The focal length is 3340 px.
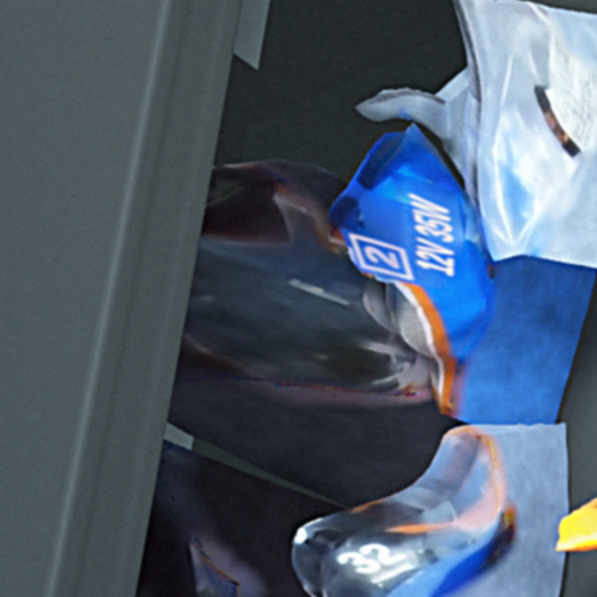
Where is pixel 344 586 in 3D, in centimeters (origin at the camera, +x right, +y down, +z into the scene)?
(1.7, 10.7, 124.9)

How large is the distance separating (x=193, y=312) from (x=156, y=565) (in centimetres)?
11.9

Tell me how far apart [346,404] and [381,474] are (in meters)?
0.033

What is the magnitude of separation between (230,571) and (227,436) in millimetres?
83

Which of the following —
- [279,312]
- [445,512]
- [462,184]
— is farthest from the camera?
[462,184]

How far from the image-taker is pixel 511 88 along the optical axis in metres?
1.289

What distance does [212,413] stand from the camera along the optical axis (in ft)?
4.505

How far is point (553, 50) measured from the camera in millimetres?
1304

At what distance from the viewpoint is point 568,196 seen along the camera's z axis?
1287 millimetres

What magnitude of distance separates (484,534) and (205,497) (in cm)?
13.4

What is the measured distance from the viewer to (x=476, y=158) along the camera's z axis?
1.278 meters

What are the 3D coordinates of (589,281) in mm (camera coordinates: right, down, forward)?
(117, -7, 1346)

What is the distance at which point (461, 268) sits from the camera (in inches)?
50.46

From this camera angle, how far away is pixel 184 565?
1.303m

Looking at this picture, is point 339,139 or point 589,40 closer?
point 589,40

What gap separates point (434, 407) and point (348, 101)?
0.268 meters

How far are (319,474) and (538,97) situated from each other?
0.599ft

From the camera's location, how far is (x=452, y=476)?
4.126 ft

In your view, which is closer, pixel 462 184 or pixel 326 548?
pixel 326 548

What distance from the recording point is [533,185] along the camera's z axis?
1283 millimetres

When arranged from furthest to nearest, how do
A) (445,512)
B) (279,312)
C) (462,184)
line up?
(462,184), (279,312), (445,512)

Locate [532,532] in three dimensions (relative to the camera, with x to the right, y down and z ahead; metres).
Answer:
(0.088, 0.088, 1.267)

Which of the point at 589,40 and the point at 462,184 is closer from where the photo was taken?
the point at 589,40
